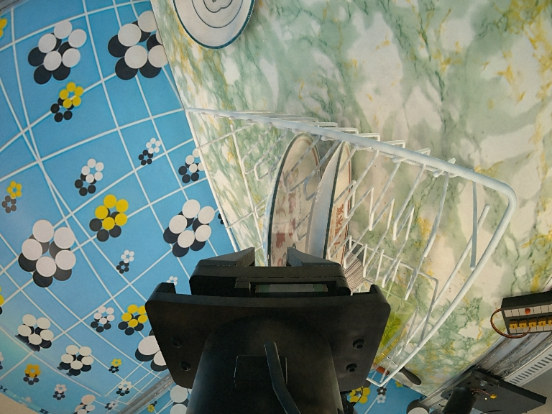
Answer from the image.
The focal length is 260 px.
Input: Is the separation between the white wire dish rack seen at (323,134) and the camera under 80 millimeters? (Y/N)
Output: N
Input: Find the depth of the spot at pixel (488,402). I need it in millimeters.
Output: about 308 millimeters
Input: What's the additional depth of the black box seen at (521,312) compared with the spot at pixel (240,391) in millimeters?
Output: about 135 millimeters
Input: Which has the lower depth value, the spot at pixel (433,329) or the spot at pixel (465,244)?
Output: the spot at pixel (433,329)
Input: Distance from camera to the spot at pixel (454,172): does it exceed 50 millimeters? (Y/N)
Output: Y
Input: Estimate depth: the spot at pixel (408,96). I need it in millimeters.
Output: about 210 millimeters
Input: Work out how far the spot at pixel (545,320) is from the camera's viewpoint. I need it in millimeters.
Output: about 163 millimeters
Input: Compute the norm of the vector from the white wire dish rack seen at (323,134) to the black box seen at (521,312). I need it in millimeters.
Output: about 321 millimeters
